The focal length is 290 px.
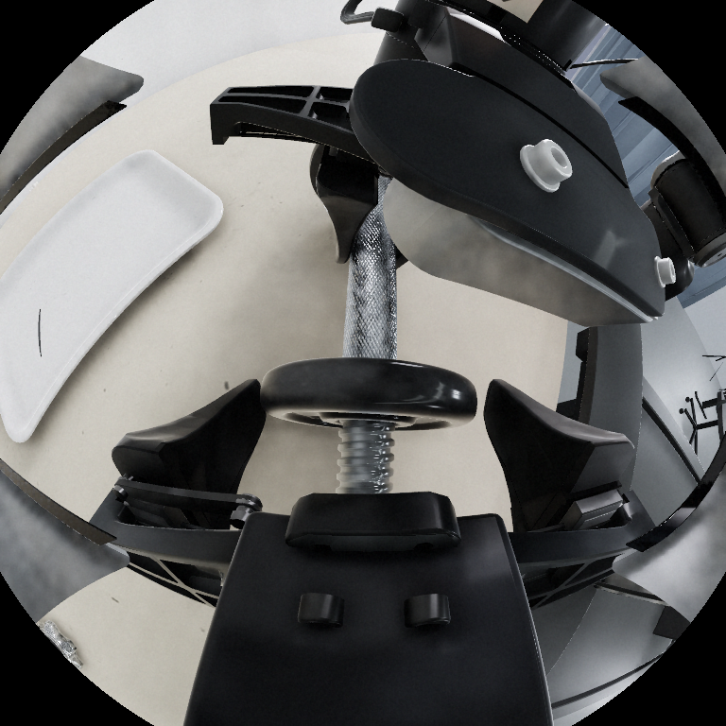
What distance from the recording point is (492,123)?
0.03m

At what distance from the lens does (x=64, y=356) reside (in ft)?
0.43

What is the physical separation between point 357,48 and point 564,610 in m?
1.05

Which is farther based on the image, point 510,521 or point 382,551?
point 510,521

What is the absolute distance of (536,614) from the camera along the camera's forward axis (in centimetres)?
11.8

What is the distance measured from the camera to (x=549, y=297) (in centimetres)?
4.8

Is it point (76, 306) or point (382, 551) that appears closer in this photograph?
point (382, 551)

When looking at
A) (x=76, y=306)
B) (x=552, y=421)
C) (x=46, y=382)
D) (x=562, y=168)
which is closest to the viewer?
(x=562, y=168)

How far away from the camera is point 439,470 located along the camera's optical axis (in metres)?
0.17

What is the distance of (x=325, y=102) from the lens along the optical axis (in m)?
0.07

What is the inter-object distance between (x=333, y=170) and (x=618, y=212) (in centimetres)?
9.8

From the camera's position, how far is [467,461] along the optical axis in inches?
6.95

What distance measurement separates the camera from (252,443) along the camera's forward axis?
118 mm

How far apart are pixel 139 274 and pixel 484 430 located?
0.28 m

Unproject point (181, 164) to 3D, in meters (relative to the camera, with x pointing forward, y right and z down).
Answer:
(0.202, -0.184, -0.200)

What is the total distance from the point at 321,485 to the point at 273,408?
0.08 meters

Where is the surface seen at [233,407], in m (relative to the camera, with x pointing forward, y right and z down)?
(0.101, -0.049, 0.017)
